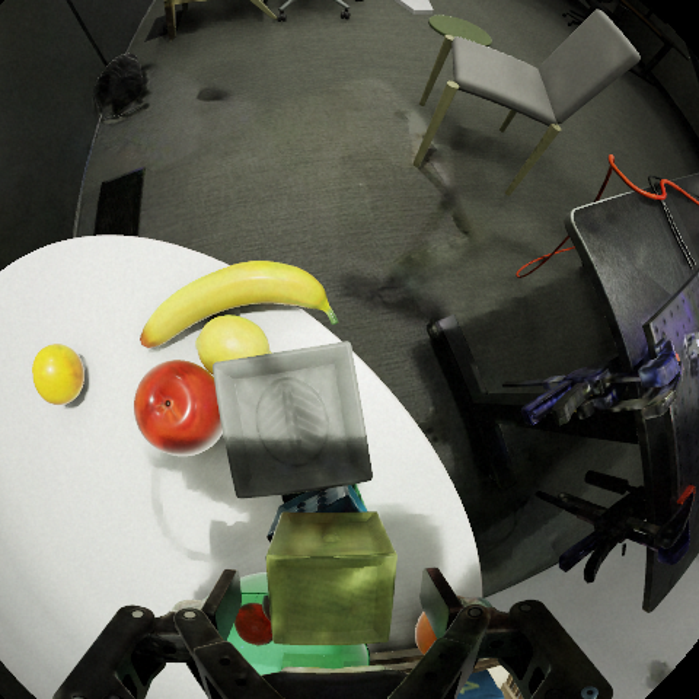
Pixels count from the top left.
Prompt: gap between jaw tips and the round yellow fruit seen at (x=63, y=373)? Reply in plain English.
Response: The separation between the fingertips and the round yellow fruit seen at (x=63, y=373) measures 28 centimetres.

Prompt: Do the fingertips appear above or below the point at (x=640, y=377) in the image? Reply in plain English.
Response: The fingertips appear below the point at (x=640, y=377) in the image.

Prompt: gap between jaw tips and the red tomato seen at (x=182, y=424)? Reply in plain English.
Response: The separation between the fingertips and the red tomato seen at (x=182, y=424) measures 13 centimetres.

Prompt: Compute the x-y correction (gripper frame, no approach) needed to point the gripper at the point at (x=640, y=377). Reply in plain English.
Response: The in-plane displacement from the gripper axis to the point at (x=640, y=377) amounts to 30 centimetres right and 9 centimetres up.

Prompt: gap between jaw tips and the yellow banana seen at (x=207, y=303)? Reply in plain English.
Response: The separation between the fingertips and the yellow banana seen at (x=207, y=303) measures 22 centimetres.

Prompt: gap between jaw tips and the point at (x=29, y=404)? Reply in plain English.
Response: The separation between the fingertips and the point at (x=29, y=404) measures 39 centimetres.

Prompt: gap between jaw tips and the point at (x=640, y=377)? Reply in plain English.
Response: The separation between the fingertips and the point at (x=640, y=377) measures 32 centimetres.

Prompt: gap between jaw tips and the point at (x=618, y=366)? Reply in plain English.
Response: The separation between the fingertips and the point at (x=618, y=366) measures 38 centimetres.

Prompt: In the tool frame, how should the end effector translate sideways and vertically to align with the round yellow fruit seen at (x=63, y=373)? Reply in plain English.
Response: The sideways and vertical offset from the gripper's axis to the round yellow fruit seen at (x=63, y=373) is 25 centimetres left and 10 centimetres up.

